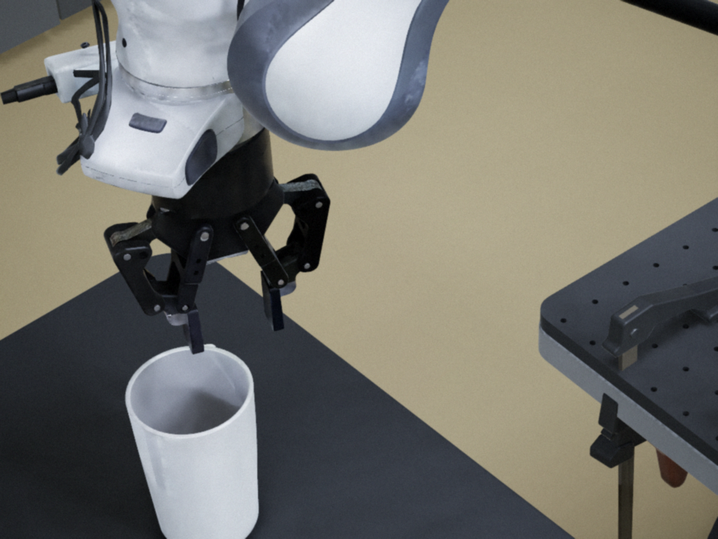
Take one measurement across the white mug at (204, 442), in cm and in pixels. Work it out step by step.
Real size: about 7.9 cm
Endpoints: (137, 447), (256, 439)
Size in pixels = sqrt((256 - 137)^2 + (447 - 439)^2) = 119 px
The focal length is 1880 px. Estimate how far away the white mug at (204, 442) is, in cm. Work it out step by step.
Distance from the camera = focal length * real size / size in pixels = 1880 * 7.9 / 119 = 124.8 cm
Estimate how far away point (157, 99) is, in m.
1.040
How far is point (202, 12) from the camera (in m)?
1.001
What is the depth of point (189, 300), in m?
1.164
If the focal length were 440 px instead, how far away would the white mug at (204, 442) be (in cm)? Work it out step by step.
Distance from the camera = focal length * real size / size in pixels = 440 * 7.9 / 119 = 29.2 cm
